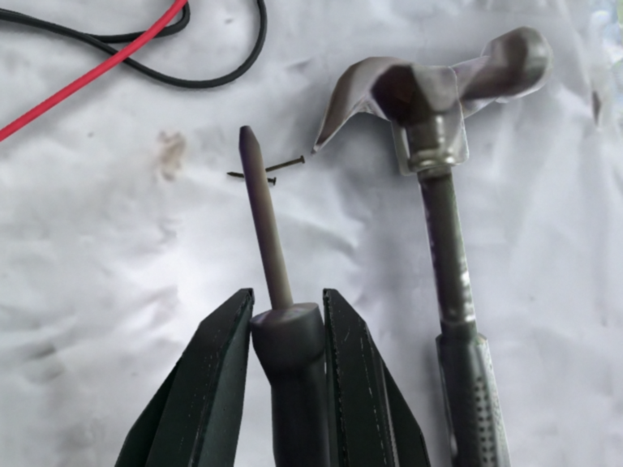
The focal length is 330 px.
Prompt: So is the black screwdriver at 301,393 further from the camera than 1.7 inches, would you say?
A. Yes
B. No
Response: A

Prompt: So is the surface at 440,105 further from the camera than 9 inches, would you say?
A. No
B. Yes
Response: A

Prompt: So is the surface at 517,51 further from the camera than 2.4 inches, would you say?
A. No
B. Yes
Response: B

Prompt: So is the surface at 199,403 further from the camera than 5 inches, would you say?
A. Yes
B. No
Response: B

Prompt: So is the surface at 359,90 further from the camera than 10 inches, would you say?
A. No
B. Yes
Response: A

